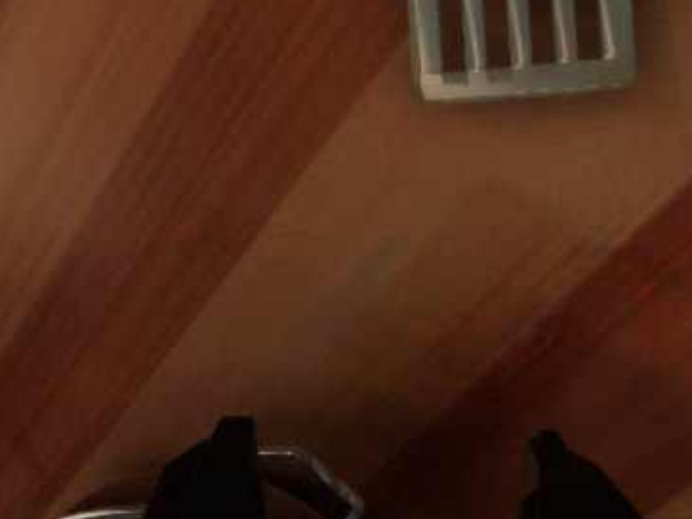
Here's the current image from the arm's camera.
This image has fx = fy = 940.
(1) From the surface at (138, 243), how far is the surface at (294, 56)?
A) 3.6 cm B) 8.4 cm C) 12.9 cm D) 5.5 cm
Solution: D) 5.5 cm
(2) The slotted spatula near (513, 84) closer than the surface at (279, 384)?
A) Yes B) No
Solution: A) Yes
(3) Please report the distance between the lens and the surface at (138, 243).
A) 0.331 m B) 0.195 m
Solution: B) 0.195 m
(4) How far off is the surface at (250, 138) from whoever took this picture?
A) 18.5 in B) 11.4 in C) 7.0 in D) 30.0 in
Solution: C) 7.0 in
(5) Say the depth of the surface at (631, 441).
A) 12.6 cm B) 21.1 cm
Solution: B) 21.1 cm
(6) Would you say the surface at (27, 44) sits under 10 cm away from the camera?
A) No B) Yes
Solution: A) No
